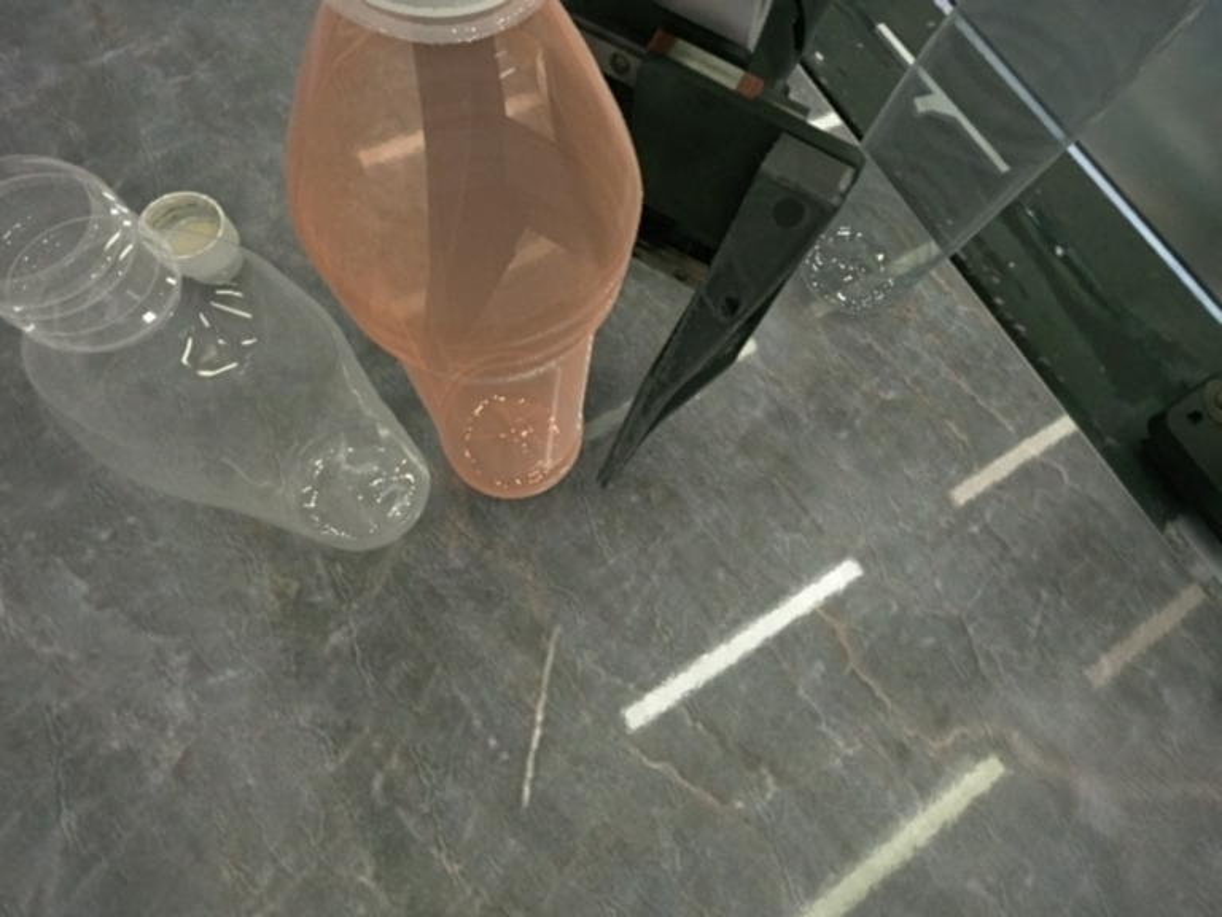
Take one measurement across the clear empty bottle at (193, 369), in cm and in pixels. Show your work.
Physical size ≈ 5.5 cm
Endpoints: (138, 482), (252, 251)
Size in pixels = √((252 − 138)² + (482 − 251)²) = 258 px
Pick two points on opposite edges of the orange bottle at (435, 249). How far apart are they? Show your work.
Physical size ≈ 5.8 cm
Endpoints: (304, 249), (631, 249)
Size in pixels = 631 − 304 = 327 px
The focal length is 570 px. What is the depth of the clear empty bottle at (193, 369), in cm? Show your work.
Distance = focal length × physical size / size in pixels = 570 × 5.5 / 258 = 12.2 cm
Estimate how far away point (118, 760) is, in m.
0.21
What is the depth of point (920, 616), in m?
0.26
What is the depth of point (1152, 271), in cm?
33.3
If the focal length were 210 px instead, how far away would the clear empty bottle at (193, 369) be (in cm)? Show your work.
Distance = focal length × physical size / size in pixels = 210 × 5.5 / 258 = 4.5 cm
